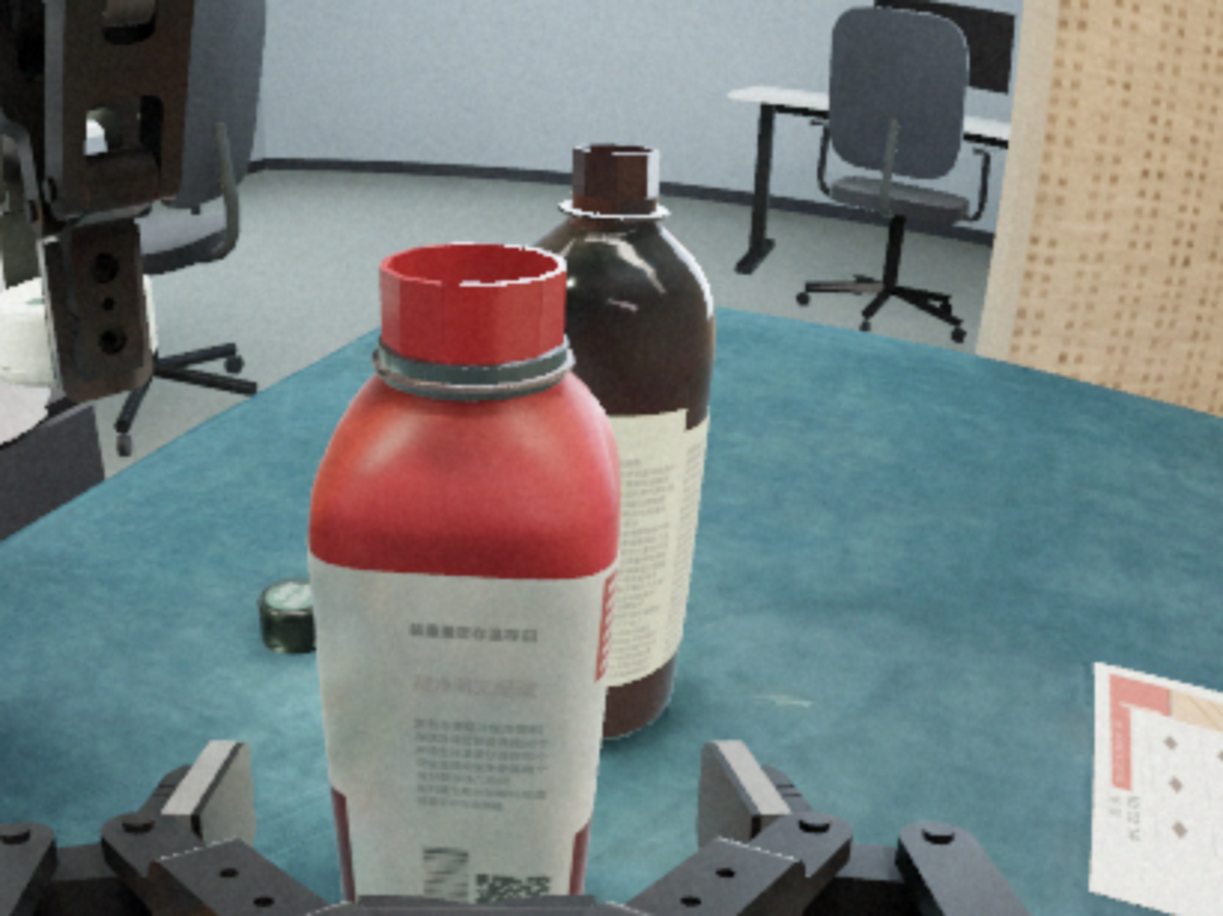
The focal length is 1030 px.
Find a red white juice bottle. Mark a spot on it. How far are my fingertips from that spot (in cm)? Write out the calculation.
Where the fingertips would meet: at (476, 780), depth: about 19.8 cm
Red white juice bottle: at (428, 463), depth: about 18.0 cm
Ahead = object depth - fingertip depth = 18.0 - 19.8 = -1.8 cm
Right of the fingertips: about -0.8 cm
Down from the fingertips: about -5.9 cm
Distance = sqrt(ahead^2 + right^2 + down^2) = sqrt((-1.8)^2 + (-0.8)^2 + (-5.9)^2) = 6.2 cm
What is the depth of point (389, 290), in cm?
18.0
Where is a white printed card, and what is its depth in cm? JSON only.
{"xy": [1197, 795], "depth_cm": 31.0}
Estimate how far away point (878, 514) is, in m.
0.498
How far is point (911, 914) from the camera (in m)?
0.137
